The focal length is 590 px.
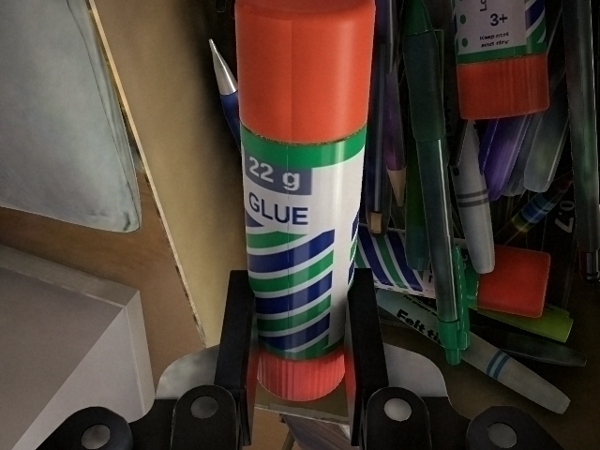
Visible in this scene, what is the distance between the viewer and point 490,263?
0.21 metres

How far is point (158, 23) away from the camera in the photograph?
7.23 inches

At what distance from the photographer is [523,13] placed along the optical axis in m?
0.17

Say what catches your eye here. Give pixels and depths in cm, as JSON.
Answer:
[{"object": "glue stick", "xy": [293, 307], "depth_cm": 13.5}, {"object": "pencil", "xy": [395, 159], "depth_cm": 20.9}, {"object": "pale marker", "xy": [473, 197], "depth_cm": 20.7}, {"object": "green pen", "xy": [427, 107], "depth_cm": 18.7}]

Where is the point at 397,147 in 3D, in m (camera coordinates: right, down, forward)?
(0.034, -0.027, 0.206)

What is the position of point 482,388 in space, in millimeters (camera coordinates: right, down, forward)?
(75, 67, 241)

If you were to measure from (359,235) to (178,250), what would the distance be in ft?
0.25

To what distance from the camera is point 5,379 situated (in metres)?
1.79

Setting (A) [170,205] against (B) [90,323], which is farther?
(B) [90,323]

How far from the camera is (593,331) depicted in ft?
0.84

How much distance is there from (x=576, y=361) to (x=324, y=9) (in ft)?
0.63

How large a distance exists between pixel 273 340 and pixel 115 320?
1.99 m

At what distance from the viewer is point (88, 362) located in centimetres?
190.6

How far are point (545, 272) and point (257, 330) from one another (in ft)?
0.40

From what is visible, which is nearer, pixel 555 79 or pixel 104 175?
pixel 555 79

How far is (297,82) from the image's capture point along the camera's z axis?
0.338 feet

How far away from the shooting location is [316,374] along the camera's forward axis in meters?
0.15

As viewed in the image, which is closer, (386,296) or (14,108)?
(386,296)
